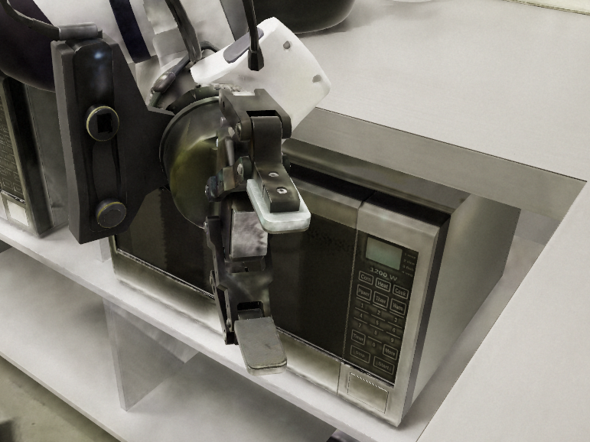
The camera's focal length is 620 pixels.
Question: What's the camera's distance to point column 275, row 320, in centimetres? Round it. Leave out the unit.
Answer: 82

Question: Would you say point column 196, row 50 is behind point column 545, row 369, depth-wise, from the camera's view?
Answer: Yes

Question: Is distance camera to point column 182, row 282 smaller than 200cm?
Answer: Yes

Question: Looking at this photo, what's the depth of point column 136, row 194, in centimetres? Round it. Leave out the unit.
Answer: 42

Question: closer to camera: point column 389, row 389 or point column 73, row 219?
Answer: point column 73, row 219

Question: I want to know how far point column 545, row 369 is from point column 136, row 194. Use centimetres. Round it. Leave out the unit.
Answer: 27

